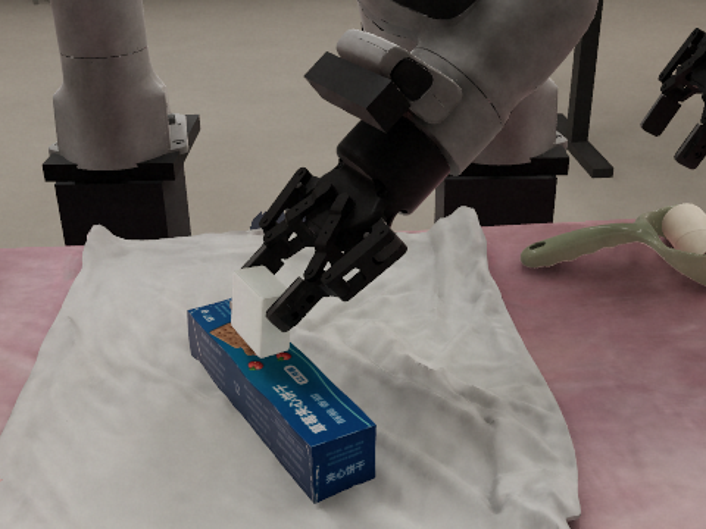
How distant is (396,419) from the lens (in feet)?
2.20

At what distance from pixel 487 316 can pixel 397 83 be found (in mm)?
281

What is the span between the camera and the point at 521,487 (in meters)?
0.59

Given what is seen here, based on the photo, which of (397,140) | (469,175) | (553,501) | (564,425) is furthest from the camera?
(469,175)

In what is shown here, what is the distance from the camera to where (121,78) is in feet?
3.58

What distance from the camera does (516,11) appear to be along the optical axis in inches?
24.51

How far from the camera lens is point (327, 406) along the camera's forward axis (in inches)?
24.20

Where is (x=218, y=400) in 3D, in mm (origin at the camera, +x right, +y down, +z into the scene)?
(-105, 107, 693)

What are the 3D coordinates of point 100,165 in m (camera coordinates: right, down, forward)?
(-0.320, -0.126, 1.119)

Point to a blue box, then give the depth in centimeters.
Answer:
[312, 412], 60.8 centimeters

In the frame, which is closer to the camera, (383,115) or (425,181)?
(383,115)

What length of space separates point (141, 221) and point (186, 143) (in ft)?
0.40

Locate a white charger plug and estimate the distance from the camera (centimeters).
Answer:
(249, 290), 63.7 centimeters

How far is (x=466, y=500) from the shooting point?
0.59 meters

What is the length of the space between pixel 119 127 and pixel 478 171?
0.46 metres

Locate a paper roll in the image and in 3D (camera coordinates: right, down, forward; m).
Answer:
[681, 222], at (0.330, -0.042, 0.904)

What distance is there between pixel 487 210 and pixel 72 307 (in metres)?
0.55

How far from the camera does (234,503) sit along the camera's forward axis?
0.60 meters

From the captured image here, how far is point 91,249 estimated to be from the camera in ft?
3.01

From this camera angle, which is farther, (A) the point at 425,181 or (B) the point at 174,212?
(B) the point at 174,212
